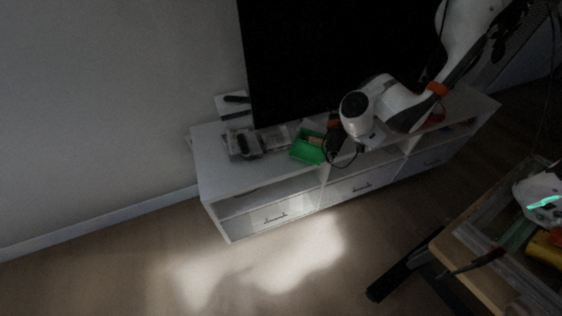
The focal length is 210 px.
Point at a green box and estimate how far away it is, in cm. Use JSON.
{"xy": [307, 149], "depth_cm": 89.3}
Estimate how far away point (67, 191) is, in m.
1.07
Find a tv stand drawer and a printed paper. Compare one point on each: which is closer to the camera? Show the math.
Tv stand drawer: pixel (248, 226), depth ≈ 110.1 cm
Printed paper: pixel (273, 137), depth ≈ 96.9 cm
Comparison: 96.9 < 110.1
Answer: printed paper
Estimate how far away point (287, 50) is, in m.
0.76
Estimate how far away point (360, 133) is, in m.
0.62
